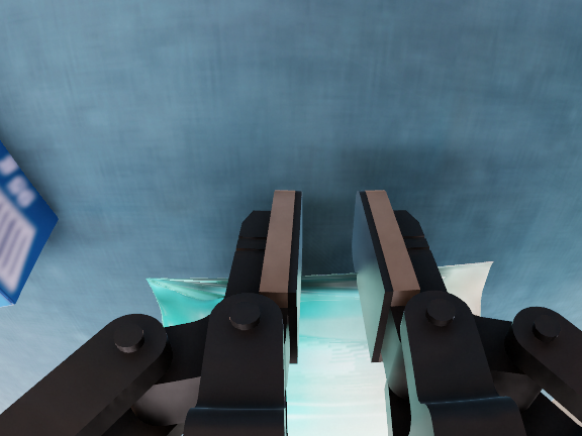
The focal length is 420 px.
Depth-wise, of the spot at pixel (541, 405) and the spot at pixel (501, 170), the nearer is the spot at pixel (541, 405).
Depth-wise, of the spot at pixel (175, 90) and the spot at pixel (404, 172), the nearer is the spot at pixel (175, 90).
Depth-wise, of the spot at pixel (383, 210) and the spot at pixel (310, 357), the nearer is the spot at pixel (383, 210).
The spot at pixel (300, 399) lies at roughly 11 cm from the camera.
